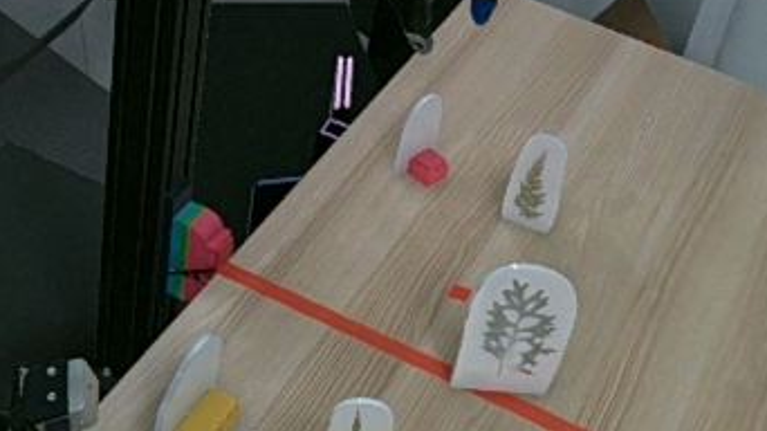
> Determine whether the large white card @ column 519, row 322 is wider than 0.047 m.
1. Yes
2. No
1
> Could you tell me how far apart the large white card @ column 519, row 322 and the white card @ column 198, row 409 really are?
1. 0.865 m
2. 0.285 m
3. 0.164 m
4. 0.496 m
2
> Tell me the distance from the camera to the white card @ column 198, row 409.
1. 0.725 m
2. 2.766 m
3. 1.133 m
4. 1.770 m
3
